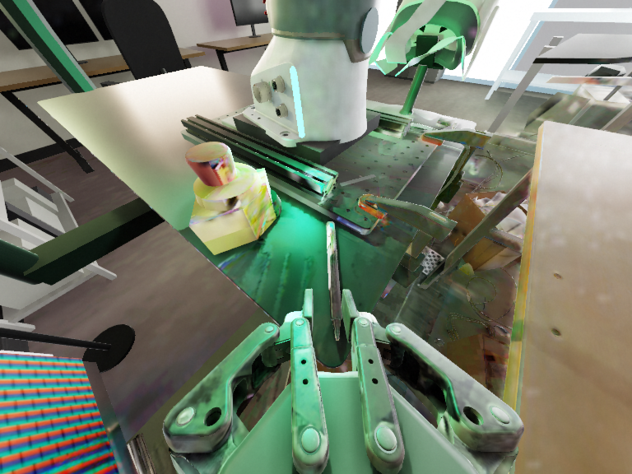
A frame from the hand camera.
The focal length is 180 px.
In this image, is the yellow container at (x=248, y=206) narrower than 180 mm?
yes
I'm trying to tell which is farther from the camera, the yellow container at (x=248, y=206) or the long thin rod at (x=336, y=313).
yellow container
